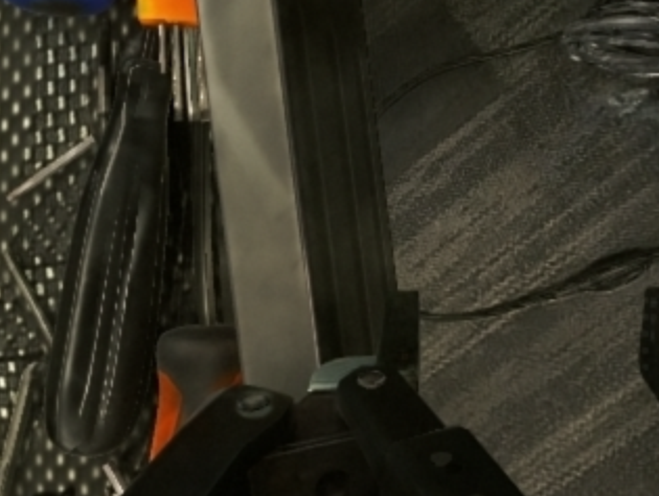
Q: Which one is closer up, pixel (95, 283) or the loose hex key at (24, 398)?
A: pixel (95, 283)
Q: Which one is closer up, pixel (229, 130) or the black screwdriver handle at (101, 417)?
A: pixel (229, 130)
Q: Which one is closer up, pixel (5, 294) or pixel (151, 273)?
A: pixel (151, 273)
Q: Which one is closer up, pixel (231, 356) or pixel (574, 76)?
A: pixel (231, 356)
